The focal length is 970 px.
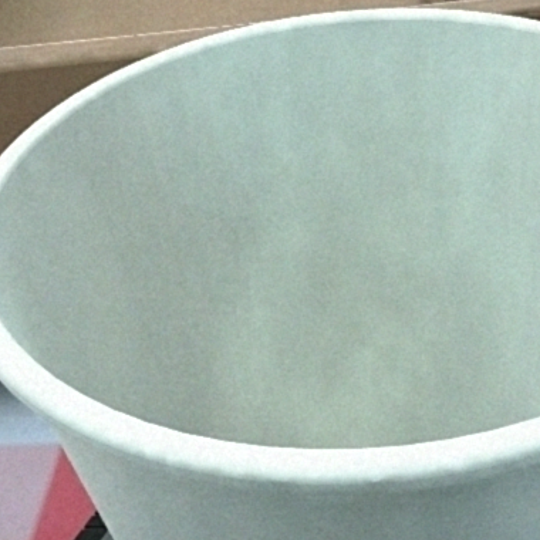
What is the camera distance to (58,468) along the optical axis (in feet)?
0.88

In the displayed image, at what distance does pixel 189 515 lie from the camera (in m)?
0.07

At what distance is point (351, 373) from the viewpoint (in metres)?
0.14

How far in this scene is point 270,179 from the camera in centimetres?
12.6

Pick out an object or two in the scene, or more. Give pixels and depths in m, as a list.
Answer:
- white paper cup [401,368]: 0.143 m

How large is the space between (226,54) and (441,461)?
6.9cm

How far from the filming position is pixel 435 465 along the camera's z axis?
0.06 meters

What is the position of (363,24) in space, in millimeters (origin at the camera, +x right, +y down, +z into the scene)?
(11, -30, 116)

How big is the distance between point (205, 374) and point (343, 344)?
0.02 metres

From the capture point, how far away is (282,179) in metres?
0.13

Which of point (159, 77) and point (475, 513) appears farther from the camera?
point (159, 77)

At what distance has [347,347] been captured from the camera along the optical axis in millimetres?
142

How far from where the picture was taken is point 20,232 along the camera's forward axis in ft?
0.32

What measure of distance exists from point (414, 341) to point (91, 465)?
71mm

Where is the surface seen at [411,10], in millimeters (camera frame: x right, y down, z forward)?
(17, -31, 115)

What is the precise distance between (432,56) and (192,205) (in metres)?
0.04
